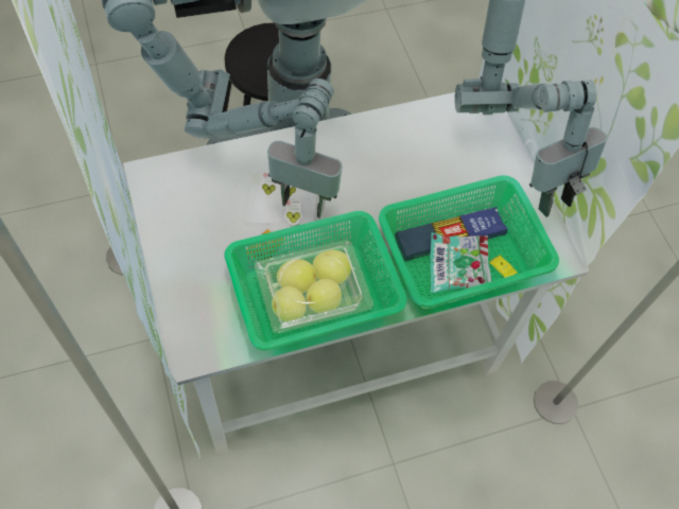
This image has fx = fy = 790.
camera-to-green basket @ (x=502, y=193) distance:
1.89 metres
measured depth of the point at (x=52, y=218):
2.71 metres
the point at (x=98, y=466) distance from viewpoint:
2.32 metres
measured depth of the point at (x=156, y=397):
2.43 metres
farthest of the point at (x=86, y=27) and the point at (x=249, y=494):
The point at (x=86, y=27)
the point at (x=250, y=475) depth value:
2.33 metres
